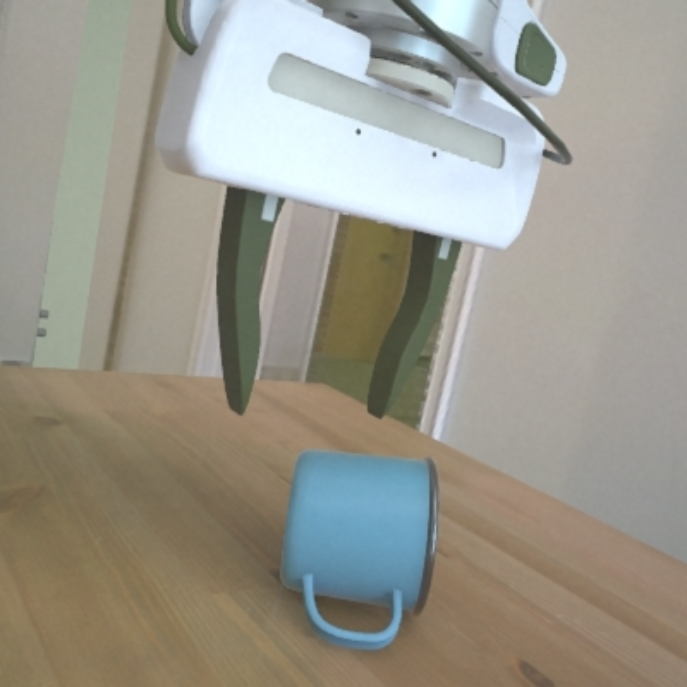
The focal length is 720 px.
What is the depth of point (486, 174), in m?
0.364
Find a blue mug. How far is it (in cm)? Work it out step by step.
Position in the image: (376, 519)
Endpoints: (351, 647), (366, 455)
Apparent size = sqrt((366 - 351)^2 + (647 - 455)^2) = 193 px
Physical size ≈ 10.1 cm
Depth = focal length * physical size / apparent size = 720 * 10.1 / 193 = 37.7 cm
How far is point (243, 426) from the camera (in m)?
0.725
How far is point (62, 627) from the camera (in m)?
0.340
